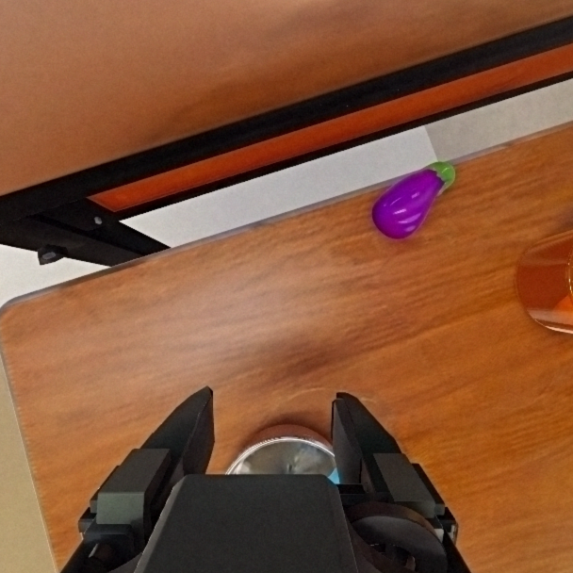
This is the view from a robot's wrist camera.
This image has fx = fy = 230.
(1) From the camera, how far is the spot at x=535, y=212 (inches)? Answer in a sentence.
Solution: The camera sees the spot at x=535, y=212 at a depth of 8 inches.
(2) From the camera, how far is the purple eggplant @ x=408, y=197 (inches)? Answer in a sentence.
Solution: The camera sees the purple eggplant @ x=408, y=197 at a depth of 7 inches.
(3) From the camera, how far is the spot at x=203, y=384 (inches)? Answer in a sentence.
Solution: The camera sees the spot at x=203, y=384 at a depth of 7 inches.
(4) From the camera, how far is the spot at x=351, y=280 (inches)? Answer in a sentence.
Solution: The camera sees the spot at x=351, y=280 at a depth of 7 inches.
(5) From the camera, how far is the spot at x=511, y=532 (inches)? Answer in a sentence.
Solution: The camera sees the spot at x=511, y=532 at a depth of 7 inches.
